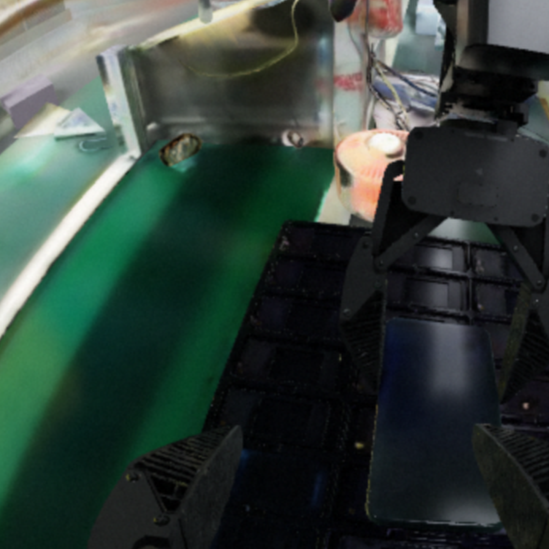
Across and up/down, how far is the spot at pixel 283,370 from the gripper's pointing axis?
In the gripper's own frame, pointing the fingers straight at the spot at pixel 283,370 calls for a shift of 6.9 centimeters left and 9.5 centimeters down.
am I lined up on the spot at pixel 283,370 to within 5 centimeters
No.
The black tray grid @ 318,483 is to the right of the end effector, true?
No.
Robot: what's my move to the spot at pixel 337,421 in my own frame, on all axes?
1.1 centimeters left, 12.9 centimeters down and 23.2 centimeters forward to get there.
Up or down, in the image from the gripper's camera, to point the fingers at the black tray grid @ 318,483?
Down, in the image.
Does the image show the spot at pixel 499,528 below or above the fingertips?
The spot at pixel 499,528 appears below the fingertips in the image.
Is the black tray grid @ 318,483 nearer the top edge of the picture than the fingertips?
No.
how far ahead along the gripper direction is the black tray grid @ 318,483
17.7 centimeters forward.
